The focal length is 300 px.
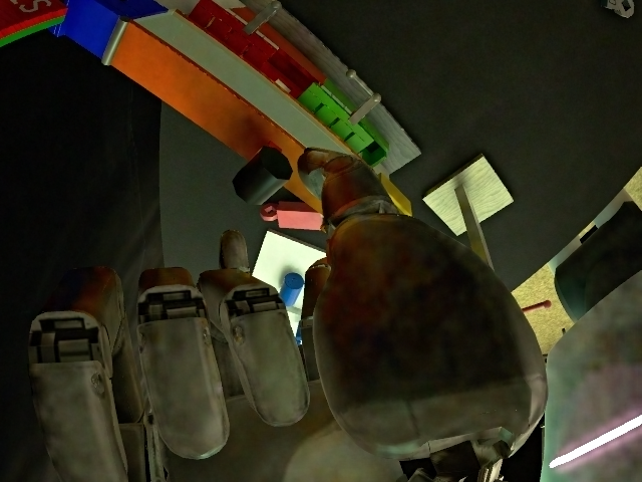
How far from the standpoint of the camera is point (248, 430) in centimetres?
6.3

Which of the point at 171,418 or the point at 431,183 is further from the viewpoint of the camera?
the point at 431,183

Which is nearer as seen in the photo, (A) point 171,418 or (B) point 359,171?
(A) point 171,418

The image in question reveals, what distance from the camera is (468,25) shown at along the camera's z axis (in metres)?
0.201

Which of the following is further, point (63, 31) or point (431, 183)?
point (431, 183)

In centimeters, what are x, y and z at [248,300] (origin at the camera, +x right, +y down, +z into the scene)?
(-1.8, 1.4, 7.0)

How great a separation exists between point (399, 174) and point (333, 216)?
27.0 centimetres

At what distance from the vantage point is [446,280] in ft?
0.158

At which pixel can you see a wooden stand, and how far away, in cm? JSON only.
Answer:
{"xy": [463, 194], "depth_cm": 30.2}

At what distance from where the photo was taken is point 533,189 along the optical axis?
12.01 inches

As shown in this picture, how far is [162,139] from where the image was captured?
341mm

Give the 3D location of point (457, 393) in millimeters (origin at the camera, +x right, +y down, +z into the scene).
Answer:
(20, 22, 36)

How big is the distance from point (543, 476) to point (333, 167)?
1.408ft

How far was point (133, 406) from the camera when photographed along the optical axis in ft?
0.204

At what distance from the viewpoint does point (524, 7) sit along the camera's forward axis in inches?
6.74

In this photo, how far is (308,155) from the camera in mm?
118

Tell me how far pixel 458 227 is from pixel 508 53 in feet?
0.725

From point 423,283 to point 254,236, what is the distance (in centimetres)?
41.1
